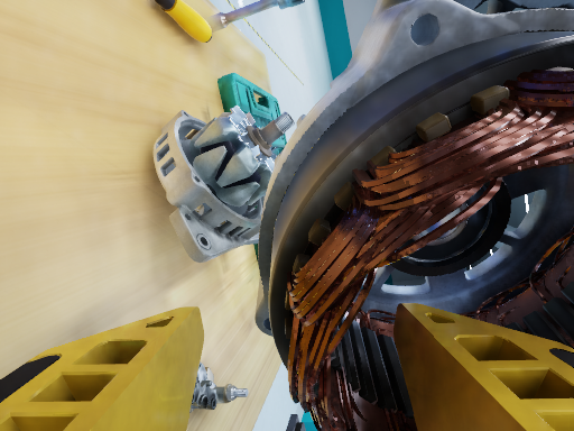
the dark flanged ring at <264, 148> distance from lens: 31.7 centimeters.
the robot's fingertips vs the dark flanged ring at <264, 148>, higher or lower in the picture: Lower.
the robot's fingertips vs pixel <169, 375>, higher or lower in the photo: Higher.
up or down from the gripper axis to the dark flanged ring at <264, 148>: Down.
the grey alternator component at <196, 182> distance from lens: 27.2 centimeters.
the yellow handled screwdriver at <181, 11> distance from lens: 37.9 centimeters.
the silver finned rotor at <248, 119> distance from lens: 34.2 centimeters.
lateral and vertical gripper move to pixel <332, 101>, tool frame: Right by 0.8 centimeters / up by 6.0 centimeters.
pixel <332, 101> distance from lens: 7.9 centimeters.
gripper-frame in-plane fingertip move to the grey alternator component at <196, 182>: Left by 7.9 centimeters / down by 3.1 centimeters.
